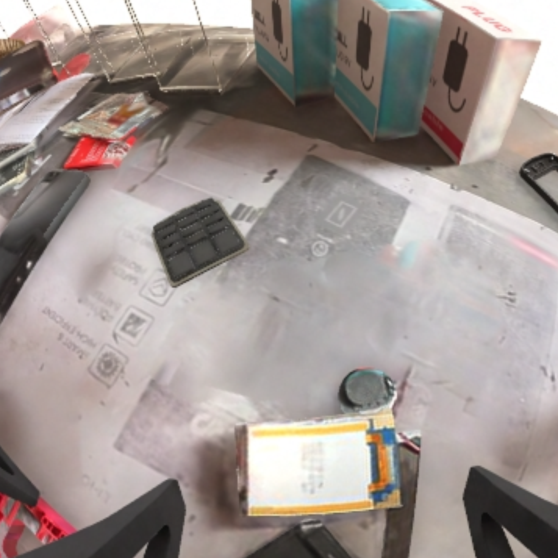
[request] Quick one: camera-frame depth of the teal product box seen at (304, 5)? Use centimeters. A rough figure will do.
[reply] I'd say 19cm.
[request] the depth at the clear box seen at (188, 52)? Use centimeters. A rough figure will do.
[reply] I'd estimate 24cm.
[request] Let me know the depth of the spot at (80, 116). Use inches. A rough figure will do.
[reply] I'd estimate 11in.
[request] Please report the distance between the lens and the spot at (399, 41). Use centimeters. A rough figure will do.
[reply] That's 17cm.
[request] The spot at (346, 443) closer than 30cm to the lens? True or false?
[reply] true
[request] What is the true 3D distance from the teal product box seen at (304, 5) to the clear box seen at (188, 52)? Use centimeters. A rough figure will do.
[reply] Close to 9cm.
